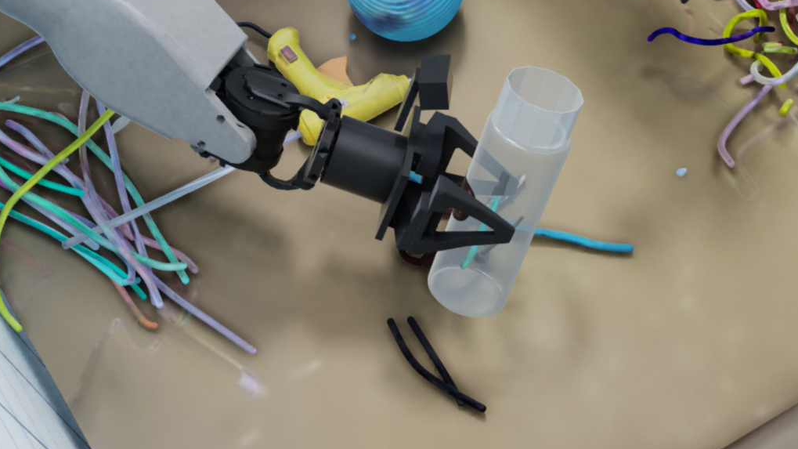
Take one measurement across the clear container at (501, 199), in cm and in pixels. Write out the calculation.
Actual span ≈ 21.3 cm
Opposite edges: (454, 312), (554, 72)
Apparent span = √((554 − 454)² + (312 − 72)²) = 260 px
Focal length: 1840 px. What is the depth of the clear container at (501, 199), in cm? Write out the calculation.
Distance = focal length × actual span / apparent span = 1840 × 21.3 / 260 = 150.7 cm
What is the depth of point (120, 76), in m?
1.41
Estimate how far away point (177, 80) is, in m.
1.39
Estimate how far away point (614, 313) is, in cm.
155.2
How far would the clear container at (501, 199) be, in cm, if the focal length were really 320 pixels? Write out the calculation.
Distance = focal length × actual span / apparent span = 320 × 21.3 / 260 = 26.2 cm
